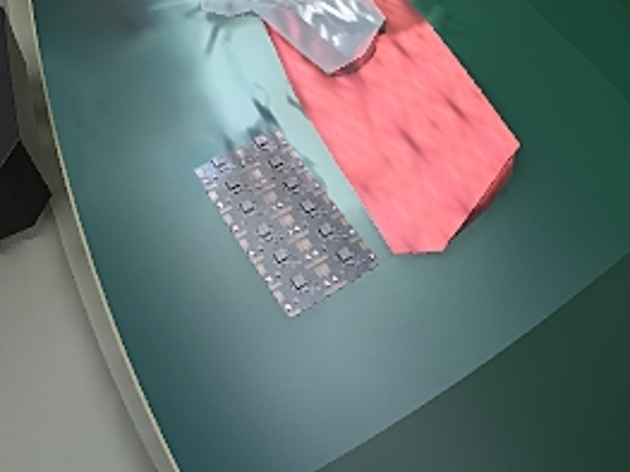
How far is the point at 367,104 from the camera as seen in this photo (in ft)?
1.430

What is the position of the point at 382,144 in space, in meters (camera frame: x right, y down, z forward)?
(0.050, -0.069, 0.417)

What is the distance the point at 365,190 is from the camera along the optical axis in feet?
1.303

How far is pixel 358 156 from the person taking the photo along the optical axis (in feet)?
1.352

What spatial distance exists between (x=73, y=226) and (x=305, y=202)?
3.314ft

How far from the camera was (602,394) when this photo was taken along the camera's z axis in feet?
1.088

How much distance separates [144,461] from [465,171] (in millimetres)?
892

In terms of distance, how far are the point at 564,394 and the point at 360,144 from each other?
0.232 meters

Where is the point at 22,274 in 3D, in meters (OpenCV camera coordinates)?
(-0.668, 0.105, 1.170)

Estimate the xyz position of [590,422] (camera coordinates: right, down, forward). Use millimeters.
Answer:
(173, 128, 322)

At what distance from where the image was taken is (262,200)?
0.396 metres

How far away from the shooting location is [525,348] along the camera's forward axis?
0.348 m

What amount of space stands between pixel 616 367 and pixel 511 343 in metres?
0.080

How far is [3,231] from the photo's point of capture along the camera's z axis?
114.1 cm

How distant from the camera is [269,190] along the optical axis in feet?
1.312

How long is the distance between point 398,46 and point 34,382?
3.314 ft

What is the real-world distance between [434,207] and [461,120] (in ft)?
0.278

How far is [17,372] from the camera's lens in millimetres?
1065
